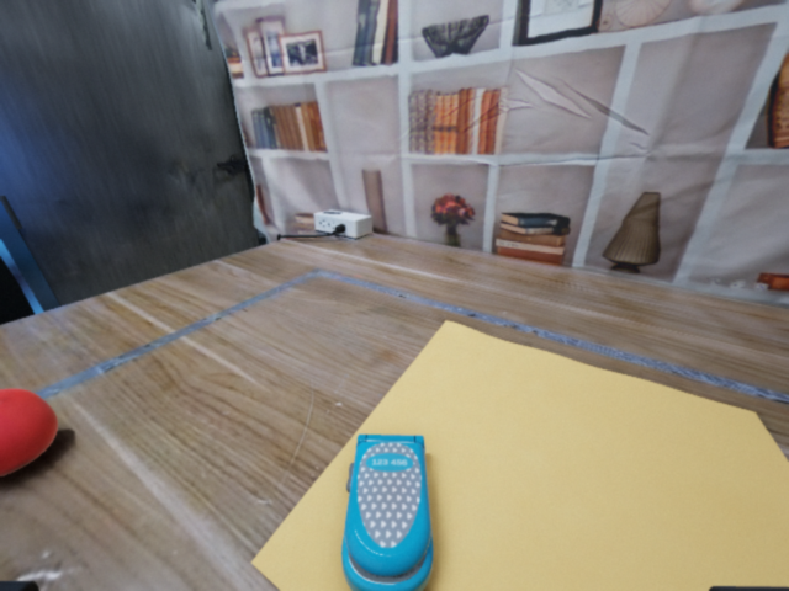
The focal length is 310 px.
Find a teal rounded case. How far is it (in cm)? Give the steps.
Position in the image: (403, 536)
Opposite edges: (346, 512), (430, 512)
Size in pixels = 430 − 346 = 84 px
True size ≈ 4.9 cm
Depth = focal length × true size ÷ size in pixels = 310 × 4.9 ÷ 84 = 18.1 cm
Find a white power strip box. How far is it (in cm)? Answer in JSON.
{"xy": [358, 227], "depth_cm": 74.1}
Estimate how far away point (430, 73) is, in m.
0.57
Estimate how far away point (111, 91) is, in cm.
130.4
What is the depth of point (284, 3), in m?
0.65
